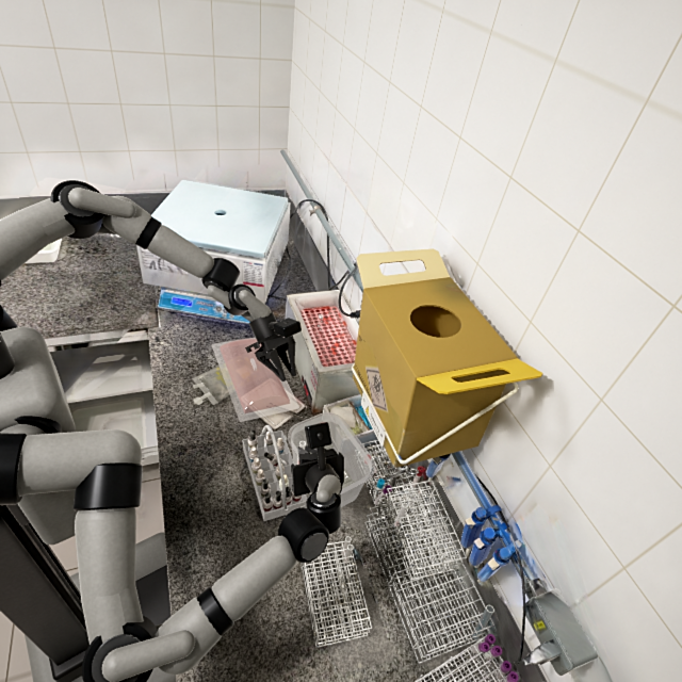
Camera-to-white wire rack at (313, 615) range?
37.3 inches
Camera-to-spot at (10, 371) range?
27.7 inches
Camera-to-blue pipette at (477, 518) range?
32.4 inches
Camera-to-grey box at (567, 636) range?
27.1 inches
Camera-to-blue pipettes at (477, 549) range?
32.1 inches
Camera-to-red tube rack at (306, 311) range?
56.5 inches
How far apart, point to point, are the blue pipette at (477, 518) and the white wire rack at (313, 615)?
15.7 inches
